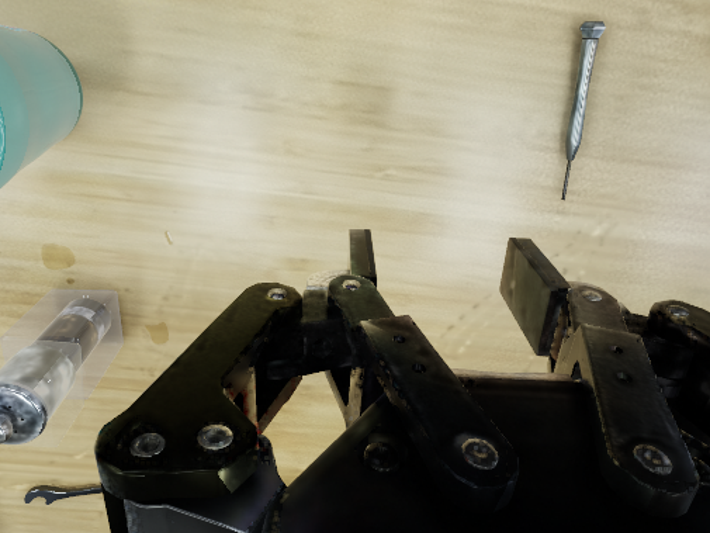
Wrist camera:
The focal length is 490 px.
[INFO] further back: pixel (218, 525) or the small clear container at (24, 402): the small clear container at (24, 402)
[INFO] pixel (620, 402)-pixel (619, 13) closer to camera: pixel (620, 402)
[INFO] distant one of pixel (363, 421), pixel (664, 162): pixel (664, 162)
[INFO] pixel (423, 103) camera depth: 243 mm
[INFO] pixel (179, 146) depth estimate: 246 mm
